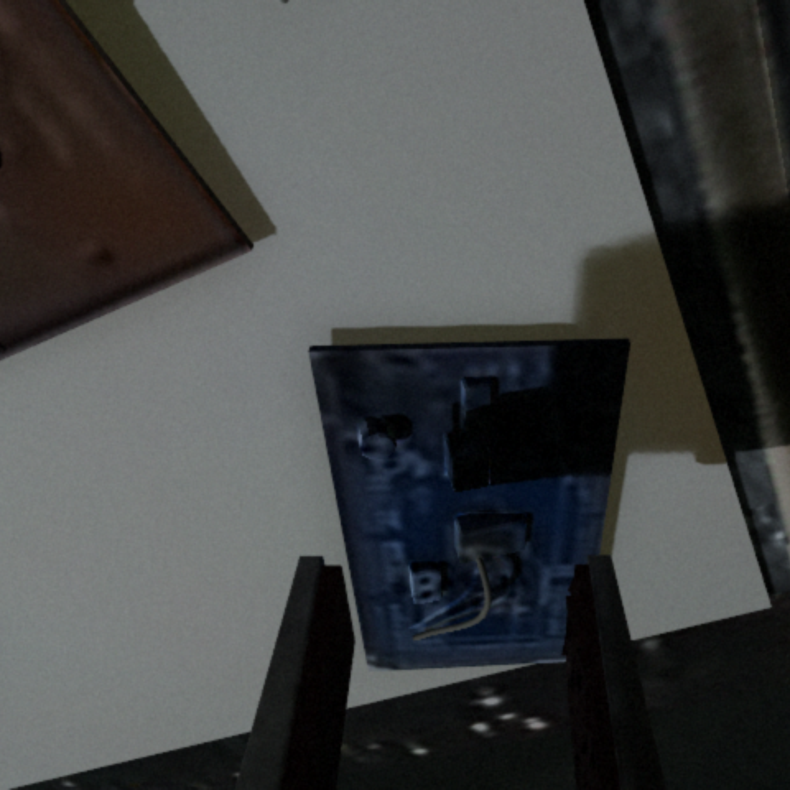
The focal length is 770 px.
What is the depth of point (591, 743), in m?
0.100
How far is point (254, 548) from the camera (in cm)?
17.4
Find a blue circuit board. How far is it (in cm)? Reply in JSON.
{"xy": [502, 432], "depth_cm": 14.3}
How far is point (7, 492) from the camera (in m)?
0.161
